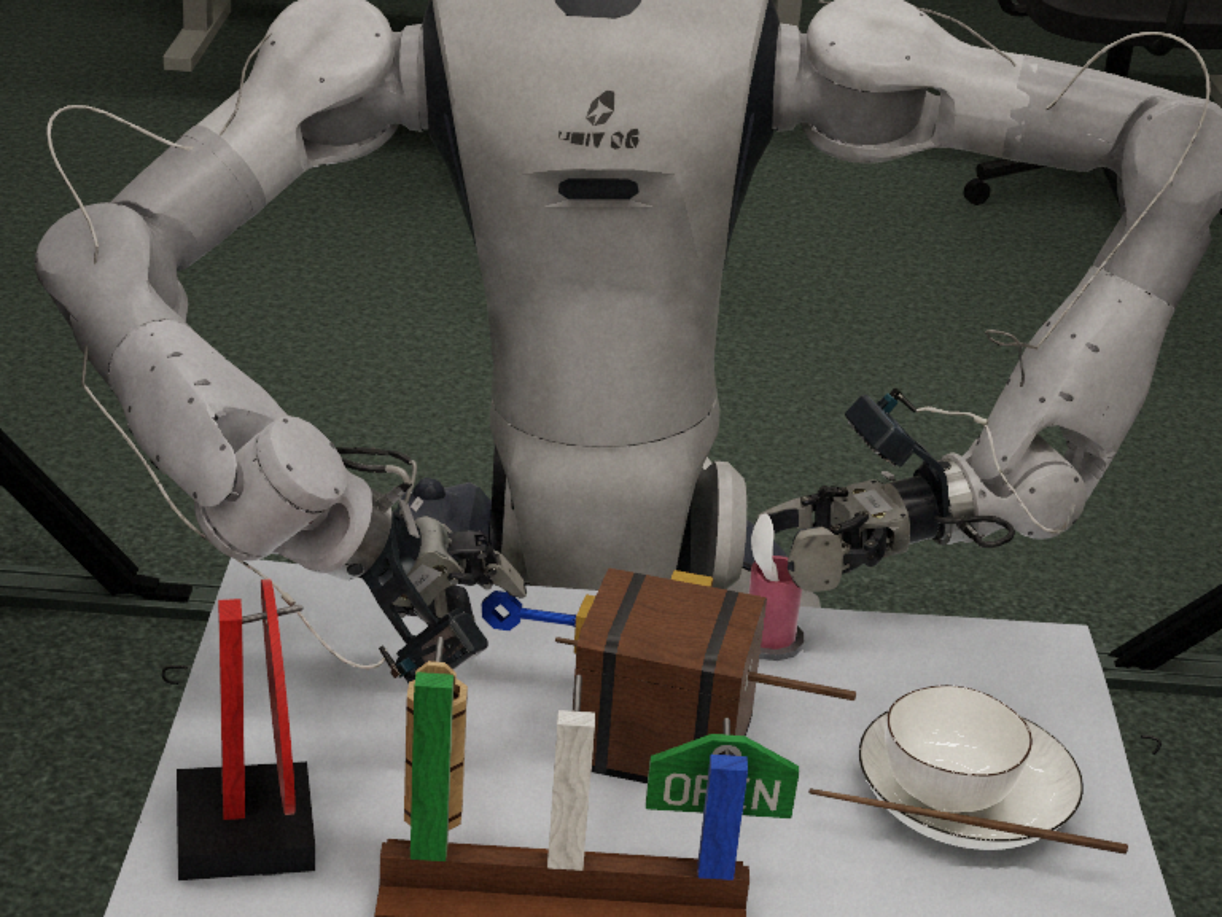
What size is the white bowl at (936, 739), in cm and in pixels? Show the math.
Real size ≈ 11.5 cm
Edges: (887, 714), (1018, 780)
Apparent size = √((1018 - 887)² + (780 - 714)²) = 147 px
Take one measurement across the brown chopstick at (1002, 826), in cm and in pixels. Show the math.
Real size ≈ 24.7 cm
Edges: (808, 790), (1127, 849)
Apparent size = √((1127 - 808)² + (849 - 790)²) = 324 px
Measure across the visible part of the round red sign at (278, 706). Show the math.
Real size ≈ 16.9 cm
Edges: (266, 579), (289, 815)
Apparent size = √((289 - 266)² + (815 - 579)²) = 237 px
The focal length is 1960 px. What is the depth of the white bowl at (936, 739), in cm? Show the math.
Depth = focal length · real size / apparent size = 1960 · 11.5 / 147 = 153.3 cm
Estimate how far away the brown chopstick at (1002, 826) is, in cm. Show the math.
Depth = focal length · real size / apparent size = 1960 · 24.7 / 324 = 149.4 cm
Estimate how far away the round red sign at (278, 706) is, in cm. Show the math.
Depth = focal length · real size / apparent size = 1960 · 16.9 / 237 = 139.8 cm
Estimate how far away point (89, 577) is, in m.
2.882
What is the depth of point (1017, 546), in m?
3.173
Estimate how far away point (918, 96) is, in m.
1.756
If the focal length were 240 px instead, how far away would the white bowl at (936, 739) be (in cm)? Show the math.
Depth = focal length · real size / apparent size = 240 · 11.5 / 147 = 18.8 cm
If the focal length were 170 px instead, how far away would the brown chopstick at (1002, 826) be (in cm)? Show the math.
Depth = focal length · real size / apparent size = 170 · 24.7 / 324 = 13.0 cm
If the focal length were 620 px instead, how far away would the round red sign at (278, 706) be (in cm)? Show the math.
Depth = focal length · real size / apparent size = 620 · 16.9 / 237 = 44.2 cm
